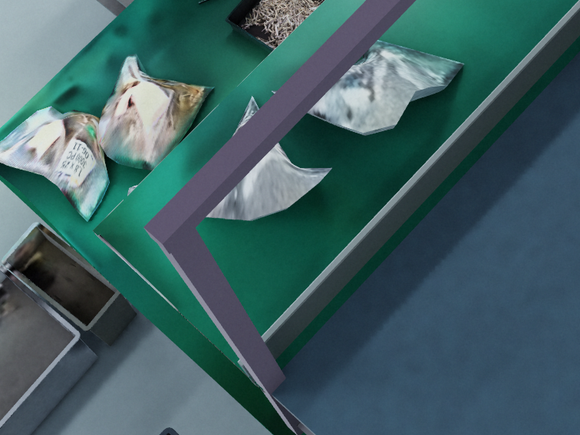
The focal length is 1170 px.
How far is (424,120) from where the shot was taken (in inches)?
75.35

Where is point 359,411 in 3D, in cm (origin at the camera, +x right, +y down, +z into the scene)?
(10.4, 29.0, 175.4)

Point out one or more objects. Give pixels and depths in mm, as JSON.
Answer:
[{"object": "narrow crate", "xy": [80, 300], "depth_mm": 2928}]

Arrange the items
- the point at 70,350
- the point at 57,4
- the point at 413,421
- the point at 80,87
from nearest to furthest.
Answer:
the point at 413,421 < the point at 80,87 < the point at 70,350 < the point at 57,4

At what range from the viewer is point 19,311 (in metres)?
2.907

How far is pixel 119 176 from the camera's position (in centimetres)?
232.5

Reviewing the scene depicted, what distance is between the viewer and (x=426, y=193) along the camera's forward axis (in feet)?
6.058

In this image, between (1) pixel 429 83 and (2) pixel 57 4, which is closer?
(1) pixel 429 83

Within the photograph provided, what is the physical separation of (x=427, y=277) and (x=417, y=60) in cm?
37.0

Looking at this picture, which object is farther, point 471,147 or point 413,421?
point 471,147

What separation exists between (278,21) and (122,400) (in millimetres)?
1101

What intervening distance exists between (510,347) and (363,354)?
0.219 m

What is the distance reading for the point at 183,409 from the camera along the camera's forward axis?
2.920m

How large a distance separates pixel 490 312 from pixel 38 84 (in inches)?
75.87

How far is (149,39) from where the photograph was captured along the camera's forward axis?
243.3 centimetres

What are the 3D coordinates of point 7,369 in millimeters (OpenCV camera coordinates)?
(-693, 373, 2856)

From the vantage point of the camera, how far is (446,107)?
1.917m

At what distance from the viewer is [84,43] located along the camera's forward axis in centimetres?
335.8
